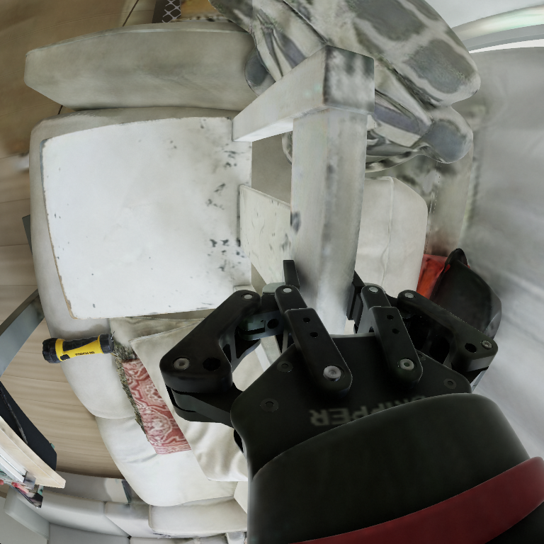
Of the two, the spot at <180, 122> and the spot at <189, 231>, which one is farther back?
Answer:
the spot at <189, 231>
Is the spot at <472, 307> further back in the scene than the spot at <361, 1>? (yes/no)
Answer:
yes
For the spot at <91, 229> and the spot at <372, 375>, whose distance to the camera is larger?
Answer:
the spot at <91, 229>
Along the optical axis, what's the offset from the spot at <222, 339> to the white small chair at <146, 182>? [cm] Roughly is fine. Write numbers in words.
Answer:
twenty centimetres
How far from the white small chair at <146, 182> is the spot at <372, 375>? [cm] Roughly is fine. Write numbers in words.
Answer:
thirty-two centimetres
